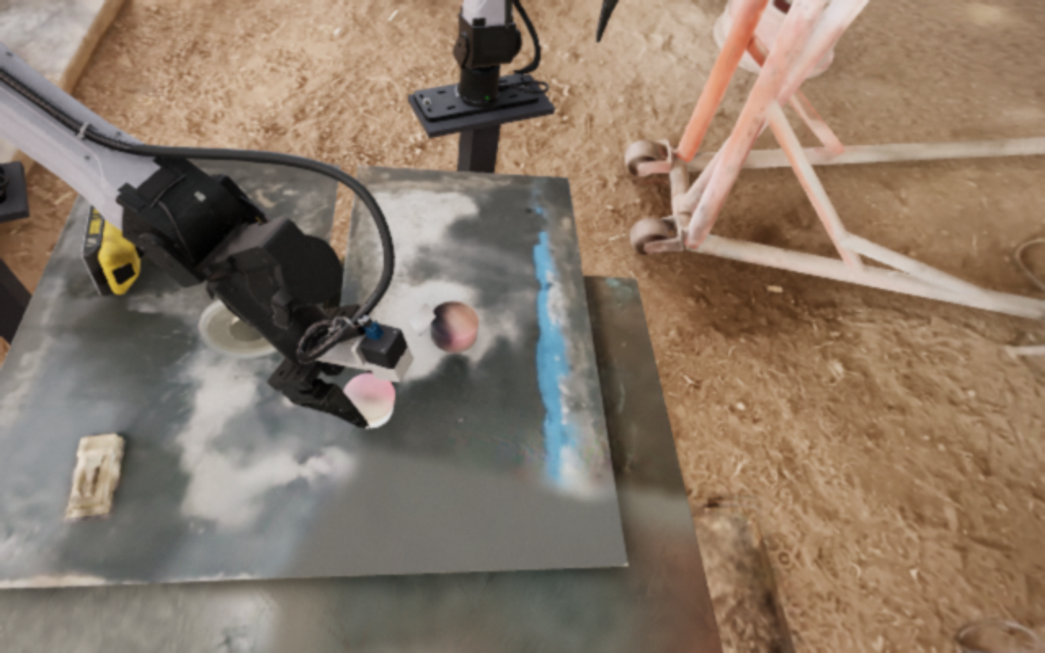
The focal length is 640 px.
width of the short round container at (451, 325) in scene (cm): 7.8
the short round container at (451, 325) camera range (cm): 77.0
distance from camera to the orange stand at (774, 80) (cm): 147.8
